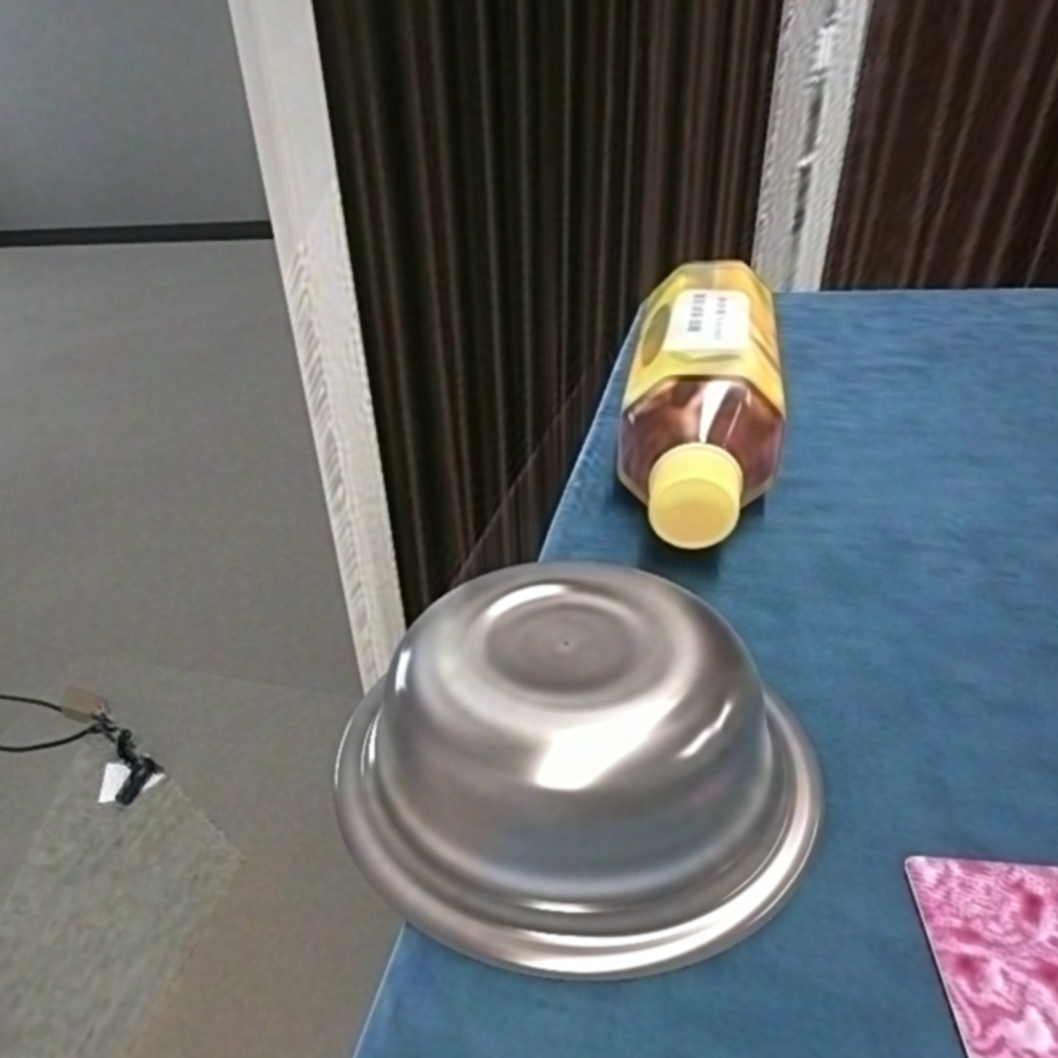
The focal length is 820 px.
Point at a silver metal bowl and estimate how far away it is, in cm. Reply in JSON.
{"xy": [619, 709], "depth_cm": 19.2}
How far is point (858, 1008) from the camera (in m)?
0.174
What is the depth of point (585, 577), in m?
0.235
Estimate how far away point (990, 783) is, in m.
0.216
